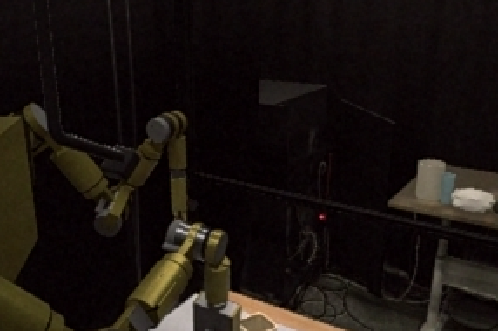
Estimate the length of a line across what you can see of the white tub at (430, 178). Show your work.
True size ≈ 16.5 cm
Edges: (428, 200), (432, 160)
Size in the image = √((432 − 428)² + (200 − 160)²) = 40 px
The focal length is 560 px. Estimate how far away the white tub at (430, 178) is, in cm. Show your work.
Depth = focal length × true size / size in the image = 560 × 16.5 / 40 = 231.0 cm
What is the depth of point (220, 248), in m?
1.053
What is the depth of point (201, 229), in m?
1.058
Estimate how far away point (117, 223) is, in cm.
155.4
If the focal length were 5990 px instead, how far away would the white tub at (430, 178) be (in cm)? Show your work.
Depth = focal length × true size / size in the image = 5990 × 16.5 / 40 = 2470.9 cm
